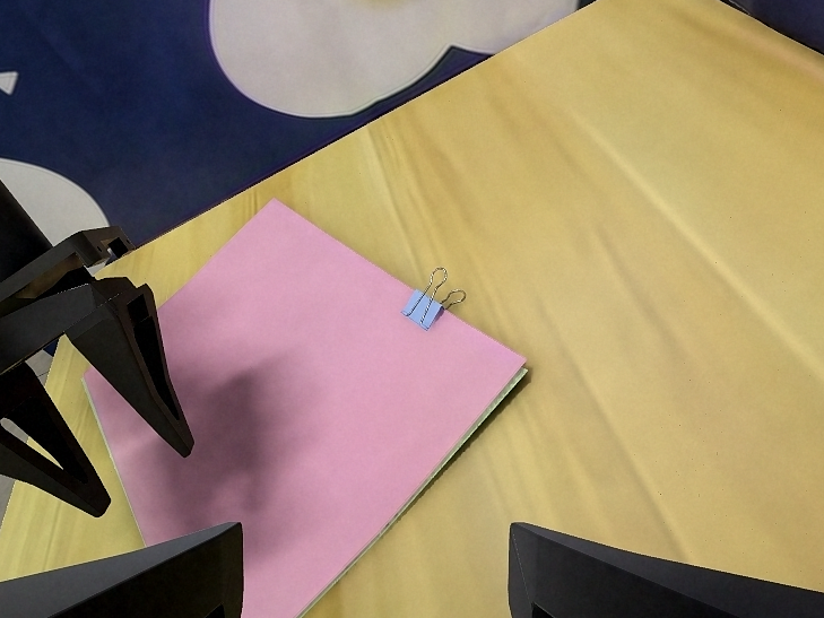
Prompt: Align with the light green paper sheet @ <486, 411>: left or right? Format: JSON
Response: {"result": "right"}

Prompt: How far left or right should I steer the arm to line up with the blue binder clip? (Unit: centimetres) Format: JSON Positive means right.
Response: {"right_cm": 3.2}

Prompt: What distance is point <540, 342> from the robot's fingertips? (Unit: centimetres) Format: JSON
Response: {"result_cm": 23.9}

